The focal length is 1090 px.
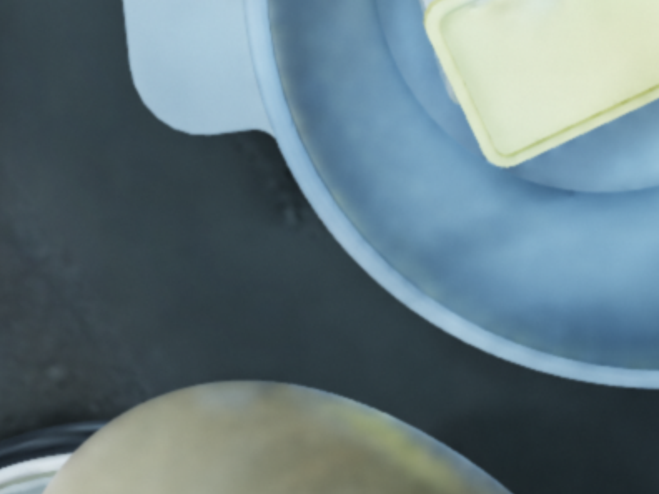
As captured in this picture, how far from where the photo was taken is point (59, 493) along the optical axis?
91 millimetres

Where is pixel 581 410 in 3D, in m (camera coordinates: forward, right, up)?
(0.220, 0.051, -0.033)

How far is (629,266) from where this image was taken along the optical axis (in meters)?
0.19

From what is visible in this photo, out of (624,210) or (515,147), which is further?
(624,210)

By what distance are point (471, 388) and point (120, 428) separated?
0.14 metres

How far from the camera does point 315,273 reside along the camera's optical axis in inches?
8.38

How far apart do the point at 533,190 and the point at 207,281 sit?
2.56 inches

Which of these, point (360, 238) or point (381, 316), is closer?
point (360, 238)

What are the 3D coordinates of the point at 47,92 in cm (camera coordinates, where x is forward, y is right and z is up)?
(20.3, -5.2, 2.9)

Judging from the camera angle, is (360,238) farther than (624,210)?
No

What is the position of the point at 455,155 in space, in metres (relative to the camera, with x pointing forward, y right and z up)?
(0.196, 0.023, 0.016)

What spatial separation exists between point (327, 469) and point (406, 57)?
12.2 centimetres

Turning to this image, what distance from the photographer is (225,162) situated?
0.677 feet

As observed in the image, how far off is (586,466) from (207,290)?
0.09 meters

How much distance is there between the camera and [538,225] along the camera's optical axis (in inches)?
7.55

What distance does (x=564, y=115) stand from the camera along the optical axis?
0.540 ft

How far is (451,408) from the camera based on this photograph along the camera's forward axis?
0.725ft

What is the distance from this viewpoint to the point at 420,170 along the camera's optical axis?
0.611 ft

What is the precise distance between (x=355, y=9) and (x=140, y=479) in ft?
0.38

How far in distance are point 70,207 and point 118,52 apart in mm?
31

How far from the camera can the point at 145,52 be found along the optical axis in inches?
5.84
